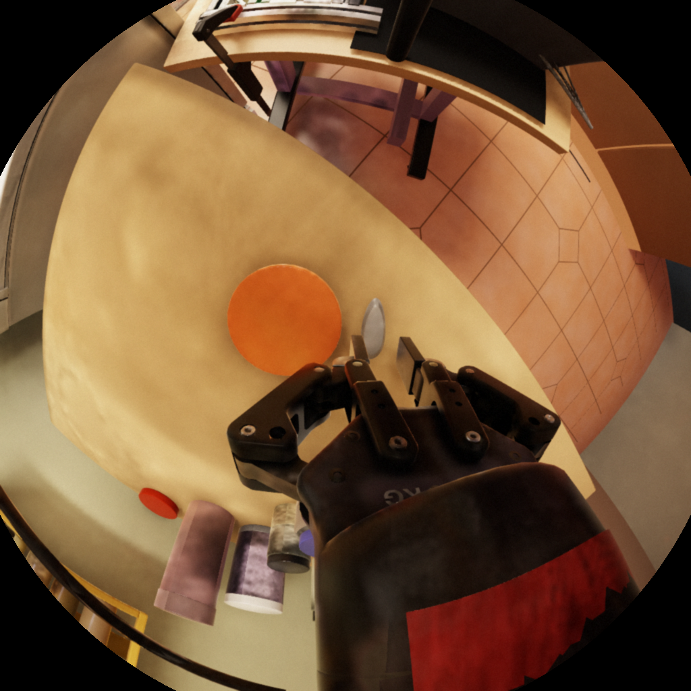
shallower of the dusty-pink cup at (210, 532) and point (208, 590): Point (208, 590)
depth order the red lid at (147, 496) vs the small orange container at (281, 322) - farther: The red lid
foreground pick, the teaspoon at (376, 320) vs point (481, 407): Point (481, 407)
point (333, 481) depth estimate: 6.5 centimeters
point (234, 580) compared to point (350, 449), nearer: Point (350, 449)
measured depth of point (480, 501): 3.4 centimeters
